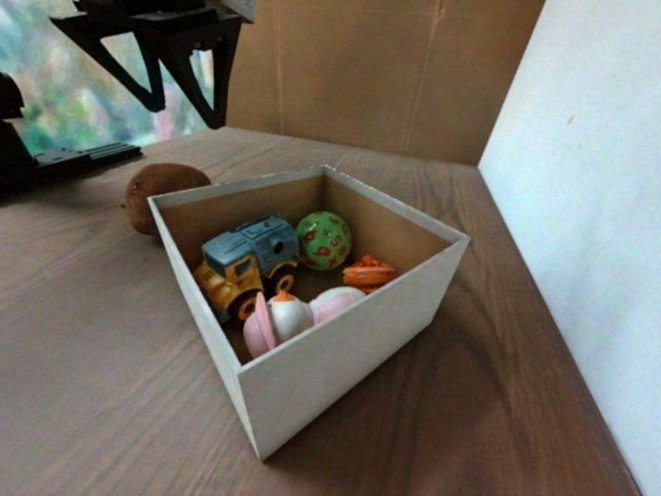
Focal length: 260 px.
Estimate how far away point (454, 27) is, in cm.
56.7
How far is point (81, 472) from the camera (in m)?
0.150
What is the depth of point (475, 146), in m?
0.680
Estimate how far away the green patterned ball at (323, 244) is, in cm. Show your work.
Actual span ≈ 6.2 cm
Endpoints: (322, 211), (324, 269)
Span in the image = √((324 - 322)² + (269 - 211)²) = 58 px
Depth = focal length · actual span / span in the image = 260 · 6.2 / 58 = 27.8 cm
